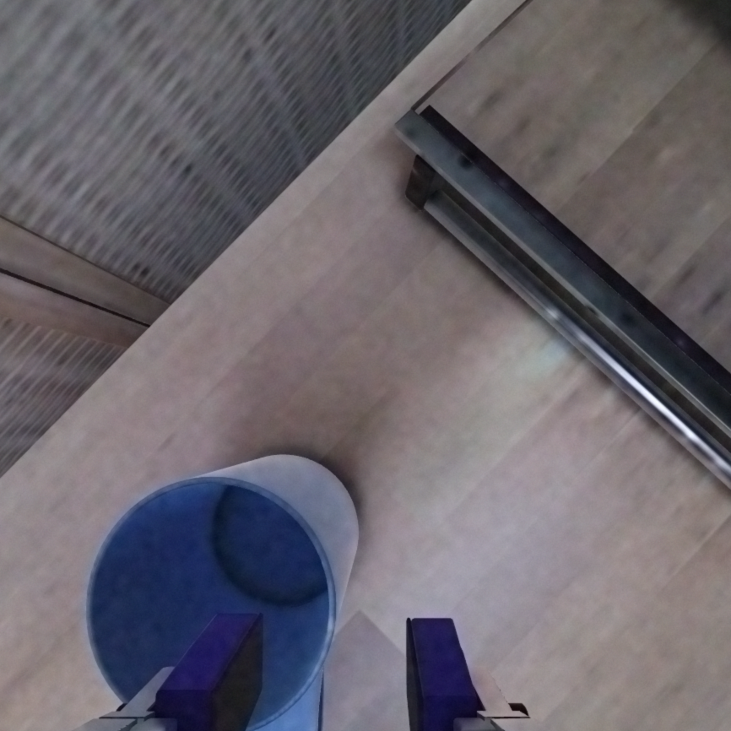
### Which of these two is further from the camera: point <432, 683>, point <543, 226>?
Of point <432, 683> and point <543, 226>, the one with the larger depth is point <543, 226>.

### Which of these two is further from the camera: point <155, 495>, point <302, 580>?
Of point <155, 495> and point <302, 580>, the one with the larger depth is point <302, 580>.

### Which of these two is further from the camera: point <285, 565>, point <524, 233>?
Of point <285, 565> and point <524, 233>, the one with the larger depth is point <285, 565>.

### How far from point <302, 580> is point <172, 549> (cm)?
The vector from point <172, 549> to point <302, 580> has a length of 7.0 centimetres.

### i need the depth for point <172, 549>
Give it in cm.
The depth of point <172, 549> is 20.5 centimetres.

